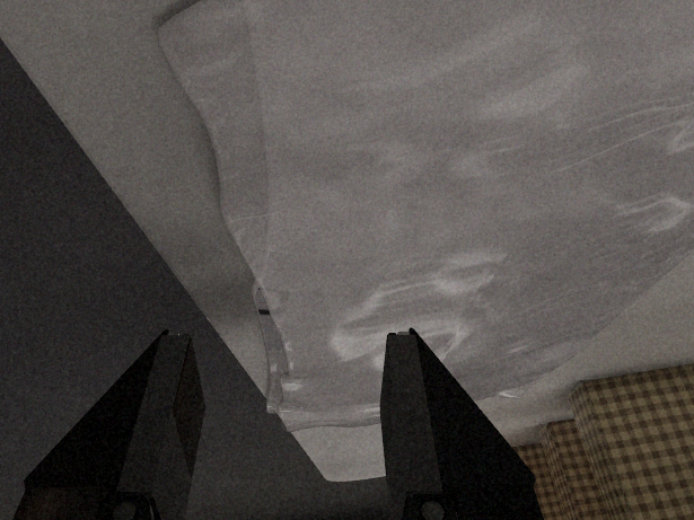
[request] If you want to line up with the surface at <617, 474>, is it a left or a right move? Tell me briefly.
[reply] Confirmed: right.
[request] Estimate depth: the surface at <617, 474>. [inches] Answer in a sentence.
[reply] It's roughly 10.4 in from the lens.
